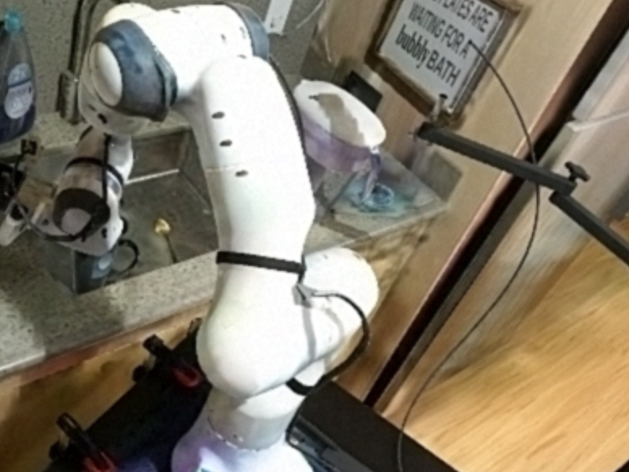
Q1. Report the depth value at the dish soap bottle at (5, 78). Roughly is fine.
A1. About 1.3 m.

Q2. How far are the point at (441, 140) and the dish soap bottle at (5, 78) from each other? Roughly is fine.
A2. That's roughly 0.8 m.

Q3. What's the distance to the point at (401, 33) from the camera position? Roughly is fine.
A3. That's 1.8 m.

Q4. quick q: the point at (255, 294) under 0.4 m from the cam?
A4. no

Q5. What's the difference between how far the point at (488, 205) is and how far the point at (221, 407) is from the camera? Roughly is fine.
A5. Just about 0.9 m.

Q6. Camera distance of the point at (441, 140)? Roughly is fine.
A6. Approximately 1.1 m.

Q7. What depth would a depth sensor at the camera report for the point at (493, 227)? Roughly is fine.
A7. Close to 1.8 m.

Q8. Please determine how far apart the point at (493, 227) and the point at (255, 294) are. Roughly is fine.
A8. Somewhere around 1.2 m.

